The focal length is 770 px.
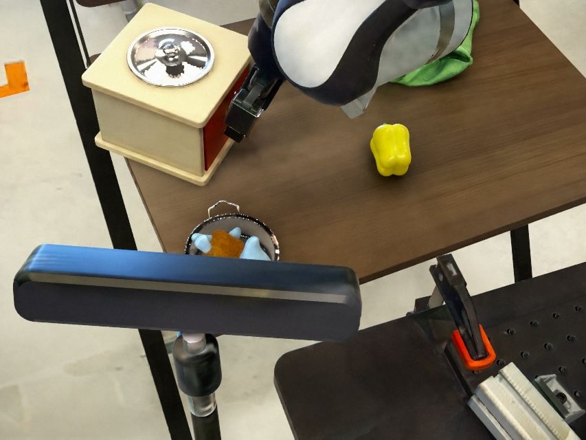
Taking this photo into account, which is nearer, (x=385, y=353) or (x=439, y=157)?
(x=385, y=353)

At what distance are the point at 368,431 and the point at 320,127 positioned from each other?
0.437m

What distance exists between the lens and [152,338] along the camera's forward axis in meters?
1.147

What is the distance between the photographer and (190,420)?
1461 mm

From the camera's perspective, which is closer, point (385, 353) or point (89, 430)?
point (385, 353)

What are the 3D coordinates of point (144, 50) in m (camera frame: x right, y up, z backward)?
(-0.167, 0.191, -0.875)

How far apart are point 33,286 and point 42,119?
162.3 centimetres

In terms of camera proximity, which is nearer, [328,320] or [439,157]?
[328,320]

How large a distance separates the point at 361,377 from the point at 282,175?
1.033 feet

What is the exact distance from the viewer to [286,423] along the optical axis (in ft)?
4.818

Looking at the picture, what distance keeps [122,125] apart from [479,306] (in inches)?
17.57

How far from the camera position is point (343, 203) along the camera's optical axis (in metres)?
0.905

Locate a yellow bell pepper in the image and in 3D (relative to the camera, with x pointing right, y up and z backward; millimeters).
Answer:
(388, 148), at (113, 84, -911)

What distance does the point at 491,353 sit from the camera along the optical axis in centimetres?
68.7

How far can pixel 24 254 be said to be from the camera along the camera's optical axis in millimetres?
1664

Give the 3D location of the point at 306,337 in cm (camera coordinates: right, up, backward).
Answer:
(0.7, -6.0, -39.3)

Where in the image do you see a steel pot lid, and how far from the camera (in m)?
(177,57), 0.868 m

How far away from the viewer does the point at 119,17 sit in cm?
216.0

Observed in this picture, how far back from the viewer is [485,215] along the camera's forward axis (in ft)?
2.975
